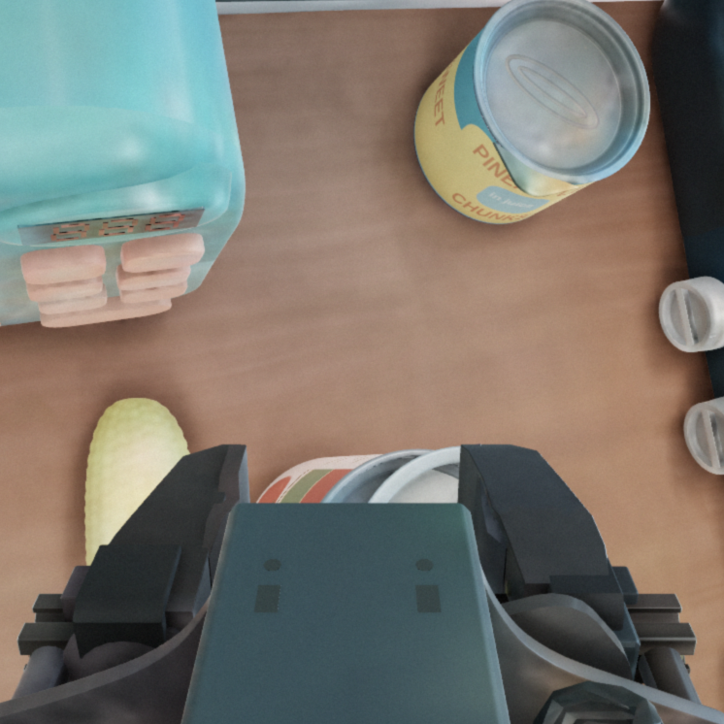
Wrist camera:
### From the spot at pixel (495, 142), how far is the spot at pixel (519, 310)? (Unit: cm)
Approximately 7.7 centimeters.

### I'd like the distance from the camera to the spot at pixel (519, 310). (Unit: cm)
About 33.5 centimeters from the camera.

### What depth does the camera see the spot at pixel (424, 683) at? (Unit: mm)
It's about 75 millimeters away.

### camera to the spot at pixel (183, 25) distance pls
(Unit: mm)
Close to 166 millimeters.

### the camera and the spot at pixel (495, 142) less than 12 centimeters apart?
No

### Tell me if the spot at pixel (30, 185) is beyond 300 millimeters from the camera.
No

